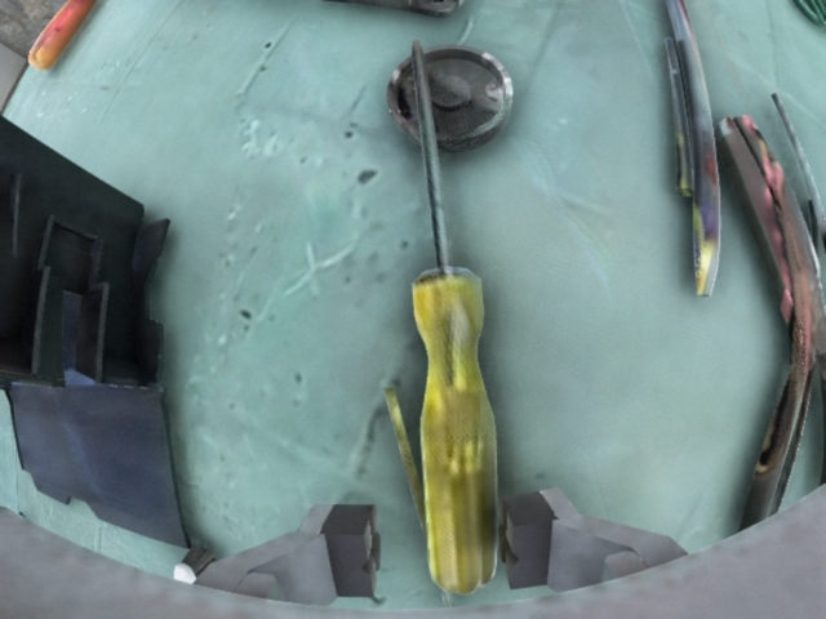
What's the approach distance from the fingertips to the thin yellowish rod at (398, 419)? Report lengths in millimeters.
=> Still 12 millimeters.
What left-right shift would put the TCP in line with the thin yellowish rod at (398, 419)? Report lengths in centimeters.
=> That's 1.1 centimeters to the left.
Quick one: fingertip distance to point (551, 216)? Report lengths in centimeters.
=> 8.7 centimeters away.
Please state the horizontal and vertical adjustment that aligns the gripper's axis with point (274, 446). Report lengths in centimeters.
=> Aligning the claw with point (274, 446) in the tool frame takes 5.0 centimeters to the left and 1.1 centimeters up.
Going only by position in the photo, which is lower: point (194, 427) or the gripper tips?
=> In the photo, the gripper tips appear lower than point (194, 427).
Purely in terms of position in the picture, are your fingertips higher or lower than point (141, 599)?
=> In the picture, the fingertips appear higher than point (141, 599).
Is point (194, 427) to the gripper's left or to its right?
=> Left!
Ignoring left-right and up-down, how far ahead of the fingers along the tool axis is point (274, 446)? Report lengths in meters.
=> 0.020 meters along the approach axis.
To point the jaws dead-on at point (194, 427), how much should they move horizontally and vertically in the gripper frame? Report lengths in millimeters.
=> It's 82 millimeters to the left and 13 millimeters up.
